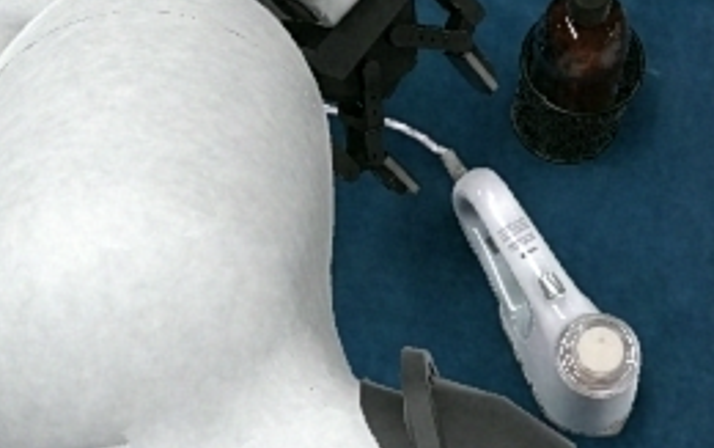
point x=556, y=37 depth from viewpoint (cm): 89.4
farther target (point x=163, y=34, the white handheld steamer located at x=539, y=298): white handheld steamer located at x=539, y=298
shallower of the black mesh pen holder located at x=523, y=133 and point x=248, y=265: point x=248, y=265
point x=591, y=224 distance to camera (cm): 101.6
